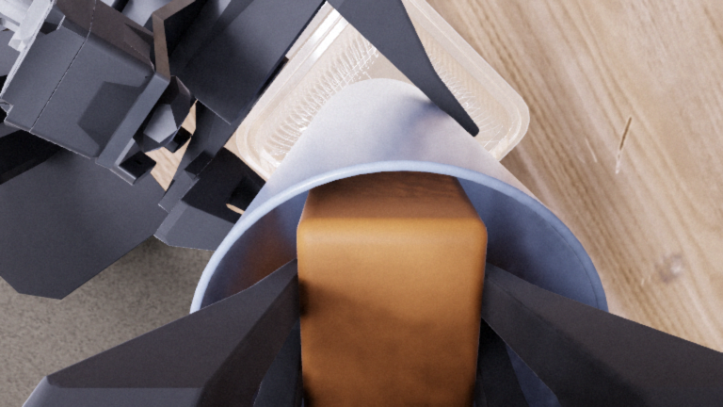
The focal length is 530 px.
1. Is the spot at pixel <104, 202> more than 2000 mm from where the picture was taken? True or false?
False.
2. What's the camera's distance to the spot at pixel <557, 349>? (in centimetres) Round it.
7
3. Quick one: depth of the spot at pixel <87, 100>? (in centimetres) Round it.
11
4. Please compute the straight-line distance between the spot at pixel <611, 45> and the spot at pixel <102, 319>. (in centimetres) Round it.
145
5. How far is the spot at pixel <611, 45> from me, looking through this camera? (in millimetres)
326
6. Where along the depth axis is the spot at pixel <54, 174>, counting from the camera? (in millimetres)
1014
